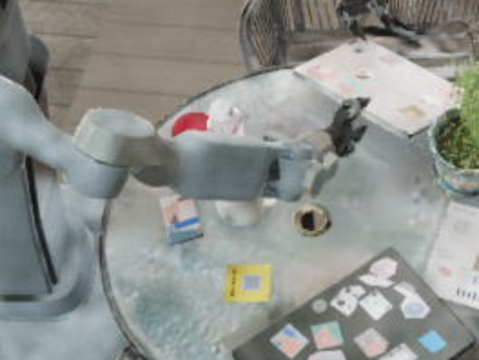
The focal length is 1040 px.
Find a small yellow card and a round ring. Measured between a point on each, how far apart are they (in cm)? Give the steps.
Small yellow card: at (245, 290), depth ≈ 188.7 cm
Round ring: at (327, 224), depth ≈ 196.3 cm
Gap in the image plane ≈ 18.6 cm
Depth gap = 196.3 - 188.7 = 7.6 cm
Total distance = √(gap in the image plane² + depth gap²) = √(18.6² + 7.6²) = 20.1 cm
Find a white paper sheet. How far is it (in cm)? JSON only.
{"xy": [456, 270], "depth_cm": 189.8}
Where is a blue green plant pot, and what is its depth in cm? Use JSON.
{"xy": [470, 148], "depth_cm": 194.2}
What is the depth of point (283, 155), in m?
1.687
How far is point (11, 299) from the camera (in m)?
2.322
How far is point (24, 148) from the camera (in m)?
1.454
